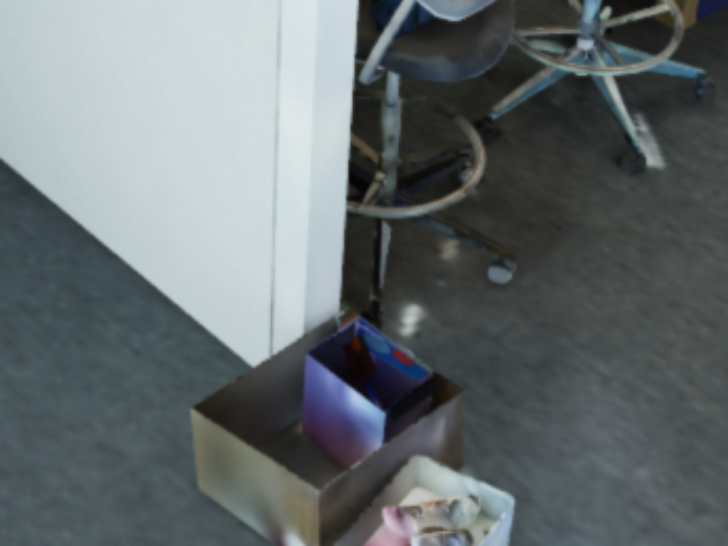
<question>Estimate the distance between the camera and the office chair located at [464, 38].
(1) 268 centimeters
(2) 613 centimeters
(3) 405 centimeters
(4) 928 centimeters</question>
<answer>(3) 405 centimeters</answer>
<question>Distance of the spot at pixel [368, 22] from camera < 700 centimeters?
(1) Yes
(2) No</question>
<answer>(1) Yes</answer>
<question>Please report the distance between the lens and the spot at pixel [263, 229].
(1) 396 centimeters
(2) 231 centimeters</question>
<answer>(1) 396 centimeters</answer>
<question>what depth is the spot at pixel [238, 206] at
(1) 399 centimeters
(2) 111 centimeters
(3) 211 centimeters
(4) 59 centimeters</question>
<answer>(1) 399 centimeters</answer>
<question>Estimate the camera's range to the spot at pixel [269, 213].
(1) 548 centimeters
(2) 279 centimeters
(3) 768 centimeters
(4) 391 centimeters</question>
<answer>(4) 391 centimeters</answer>
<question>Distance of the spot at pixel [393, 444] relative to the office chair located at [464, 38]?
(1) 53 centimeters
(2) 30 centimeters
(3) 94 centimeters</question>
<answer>(3) 94 centimeters</answer>
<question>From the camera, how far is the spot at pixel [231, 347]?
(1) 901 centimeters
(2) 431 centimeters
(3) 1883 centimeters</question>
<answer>(2) 431 centimeters</answer>
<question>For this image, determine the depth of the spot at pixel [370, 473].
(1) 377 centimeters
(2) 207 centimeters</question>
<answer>(1) 377 centimeters</answer>
